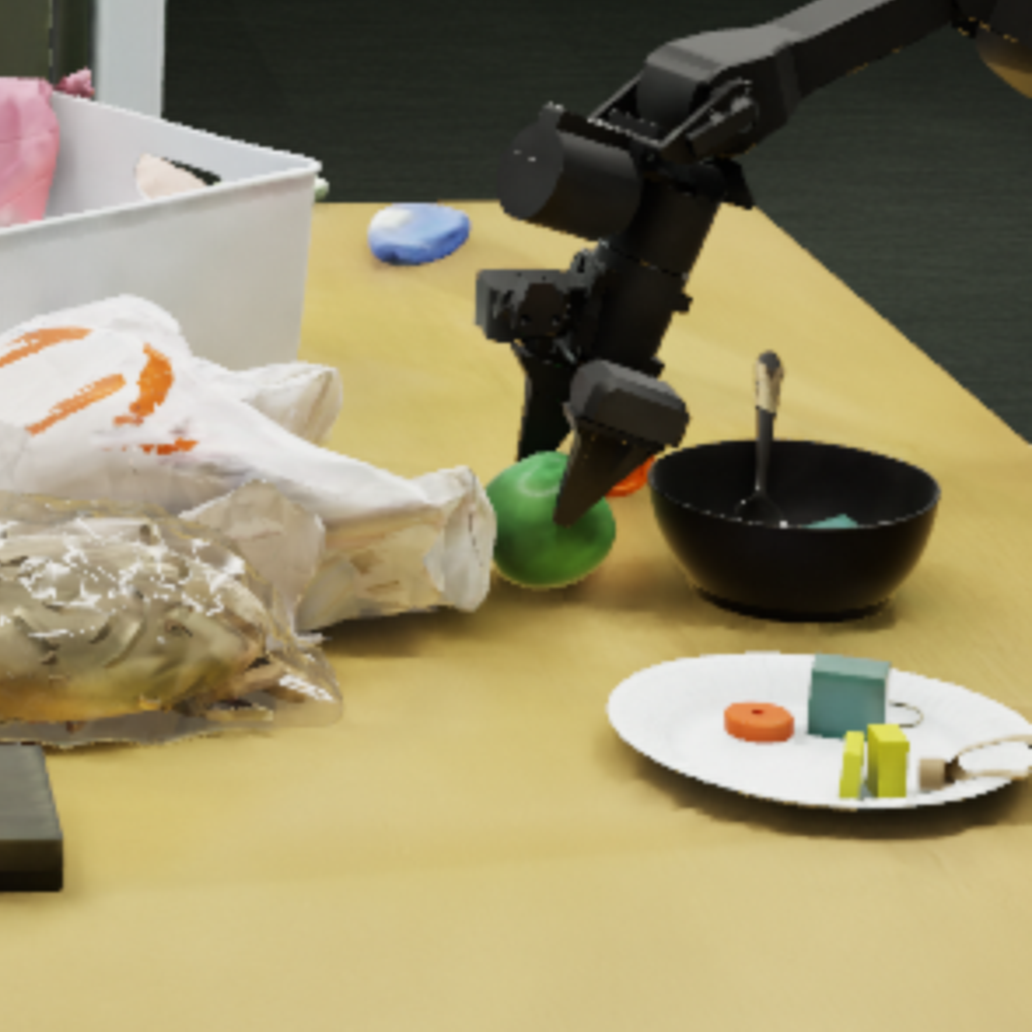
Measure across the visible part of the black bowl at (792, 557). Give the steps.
Physical size ≈ 15.6 cm
Edges: (654, 518), (926, 543)
Size in the image = √((926 - 654)² + (543 - 518)²) = 273 px
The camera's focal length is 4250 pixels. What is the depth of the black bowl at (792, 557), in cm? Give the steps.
Depth = focal length · physical size / size in the image = 4250 · 15.6 / 273 = 242.9 cm
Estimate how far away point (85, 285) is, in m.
2.693
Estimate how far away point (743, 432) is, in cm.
281.2
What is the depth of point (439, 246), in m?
3.221
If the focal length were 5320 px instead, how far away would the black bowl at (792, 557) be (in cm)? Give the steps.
Depth = focal length · physical size / size in the image = 5320 · 15.6 / 273 = 304.0 cm
